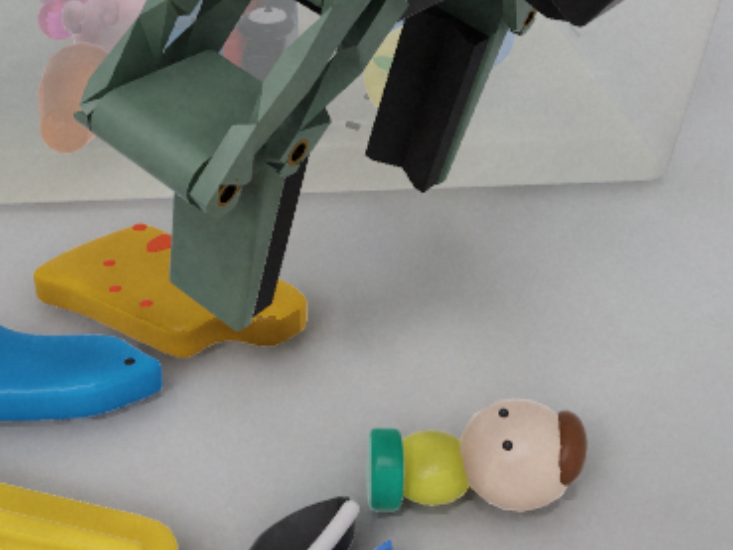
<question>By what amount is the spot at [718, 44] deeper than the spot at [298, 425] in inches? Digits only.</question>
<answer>9.5</answer>
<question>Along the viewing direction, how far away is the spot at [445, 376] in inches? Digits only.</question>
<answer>11.5</answer>
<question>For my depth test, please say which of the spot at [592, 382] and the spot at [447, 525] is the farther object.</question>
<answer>spot at [592, 382]</answer>
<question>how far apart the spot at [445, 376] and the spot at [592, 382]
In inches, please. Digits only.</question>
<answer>1.7</answer>
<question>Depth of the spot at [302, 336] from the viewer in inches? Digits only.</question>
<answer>12.0</answer>
